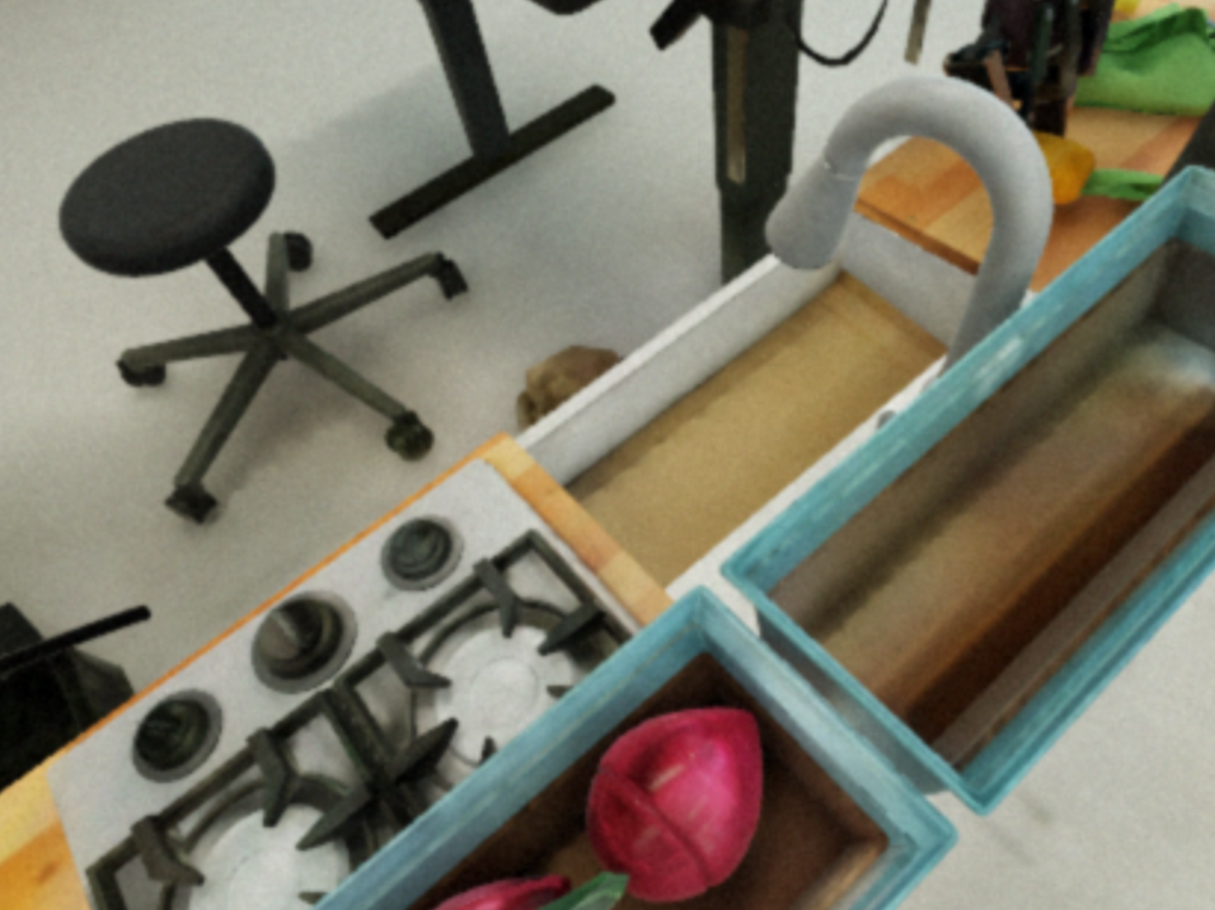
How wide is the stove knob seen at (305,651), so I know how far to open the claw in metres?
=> 0.042 m, roughly.
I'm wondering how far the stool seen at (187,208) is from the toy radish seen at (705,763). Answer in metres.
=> I get 1.066 m.
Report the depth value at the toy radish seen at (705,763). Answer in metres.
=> Approximately 0.203 m.
